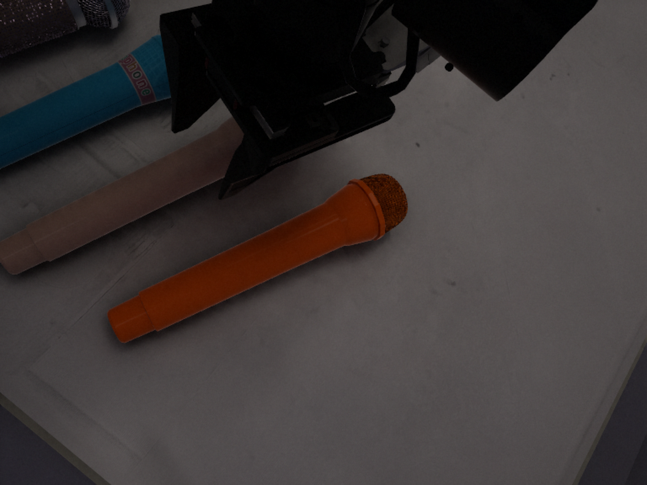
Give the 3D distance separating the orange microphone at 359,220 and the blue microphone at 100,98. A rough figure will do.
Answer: around 21 cm
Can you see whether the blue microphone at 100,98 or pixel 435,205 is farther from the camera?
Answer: pixel 435,205
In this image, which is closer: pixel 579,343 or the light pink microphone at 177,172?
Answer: the light pink microphone at 177,172
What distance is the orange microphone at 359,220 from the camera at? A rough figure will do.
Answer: around 38 cm
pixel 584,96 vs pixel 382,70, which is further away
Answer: pixel 584,96
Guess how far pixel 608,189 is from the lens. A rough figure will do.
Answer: around 51 cm
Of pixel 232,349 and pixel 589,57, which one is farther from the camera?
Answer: pixel 589,57
